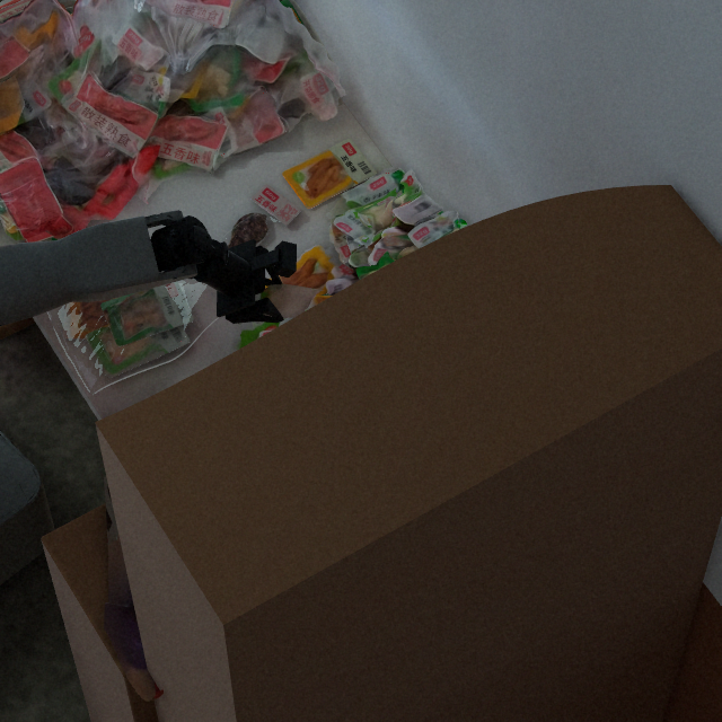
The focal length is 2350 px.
[request] Let me know the depth of the spot at (674, 282).
1: 2.72m 2: 5.71m 3: 3.94m 4: 1.88m
[reply] 1
[request] Depth of the spot at (617, 341) from the viewer?
1: 2.68m 2: 5.88m 3: 3.97m
[reply] 1
[request] distance camera the yellow packet at pixel (327, 168)
1: 3.67m 2: 7.44m
[reply] 1
